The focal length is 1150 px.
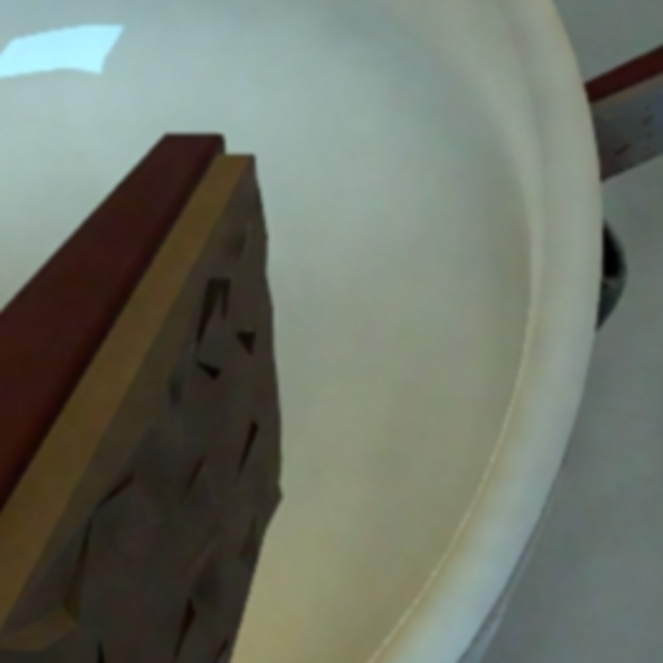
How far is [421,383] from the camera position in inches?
5.02

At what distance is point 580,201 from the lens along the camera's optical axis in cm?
8.3

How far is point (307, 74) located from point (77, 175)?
33mm

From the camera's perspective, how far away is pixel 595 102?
175 millimetres

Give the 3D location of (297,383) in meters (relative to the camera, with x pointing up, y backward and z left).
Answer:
(-0.006, -0.140, 0.004)

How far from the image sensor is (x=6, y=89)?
0.478 ft

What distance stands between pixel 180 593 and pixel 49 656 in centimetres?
1.7

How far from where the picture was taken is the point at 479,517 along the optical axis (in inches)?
3.10

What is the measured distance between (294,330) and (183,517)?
9.0cm

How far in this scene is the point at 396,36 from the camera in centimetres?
12.6

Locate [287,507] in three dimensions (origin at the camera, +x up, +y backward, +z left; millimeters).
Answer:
(-19, -134, 5)

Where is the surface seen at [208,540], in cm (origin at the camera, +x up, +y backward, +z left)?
(-0.9, -5.5, 0.5)

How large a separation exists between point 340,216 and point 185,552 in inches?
3.53

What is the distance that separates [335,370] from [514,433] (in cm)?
5.9

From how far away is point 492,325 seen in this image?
121mm

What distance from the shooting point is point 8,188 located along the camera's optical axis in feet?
0.487

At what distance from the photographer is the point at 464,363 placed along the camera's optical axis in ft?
0.404

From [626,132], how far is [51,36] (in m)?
0.091
